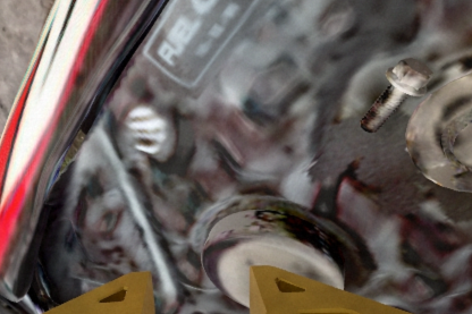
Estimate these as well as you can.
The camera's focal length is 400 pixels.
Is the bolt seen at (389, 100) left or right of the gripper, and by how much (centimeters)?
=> right by 6.6 cm
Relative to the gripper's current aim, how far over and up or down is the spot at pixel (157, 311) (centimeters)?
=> left by 1.8 cm and down by 12.4 cm
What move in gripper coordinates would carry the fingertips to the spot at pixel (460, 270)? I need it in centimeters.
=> right by 10.8 cm, down by 5.4 cm and forward by 5.6 cm
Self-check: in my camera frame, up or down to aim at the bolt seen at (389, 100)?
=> up
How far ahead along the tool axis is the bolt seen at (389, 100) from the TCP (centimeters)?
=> 5.7 cm
